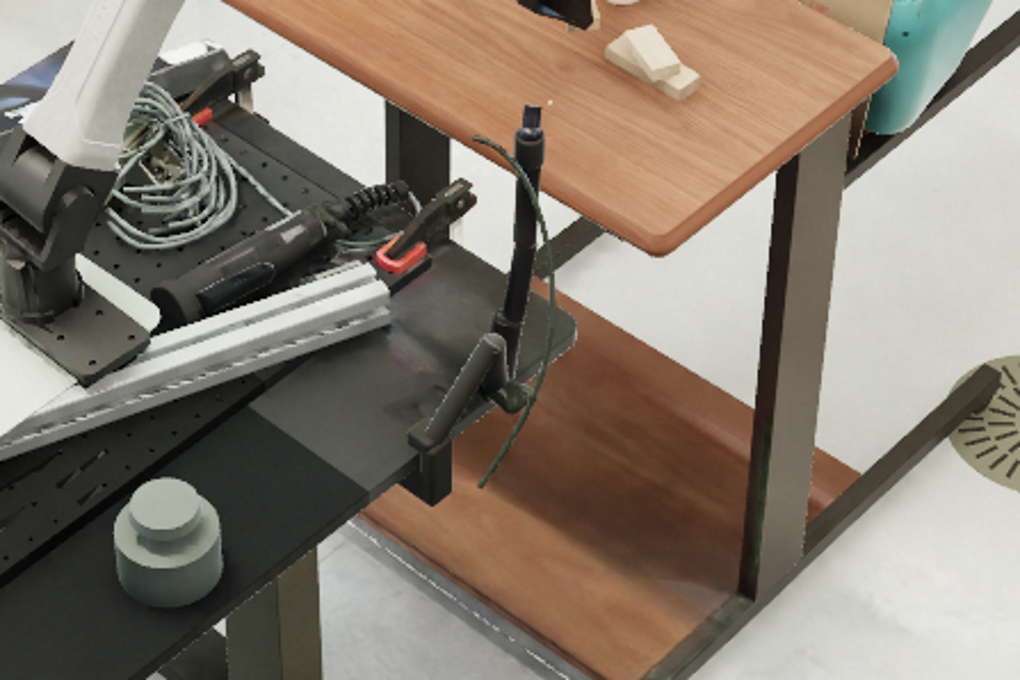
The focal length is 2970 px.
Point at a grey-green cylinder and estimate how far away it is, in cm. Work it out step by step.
Position in the image: (151, 539)
Edge pixels: (167, 479), (167, 606)
Span in the image = 606 - 479 = 127 px
Actual span ≈ 9.6 cm
Distance = focal length × actual span / span in the image = 2970 × 9.6 / 127 = 224.5 cm
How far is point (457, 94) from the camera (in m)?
2.671
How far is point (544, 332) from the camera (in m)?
2.481
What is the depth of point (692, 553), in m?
3.170
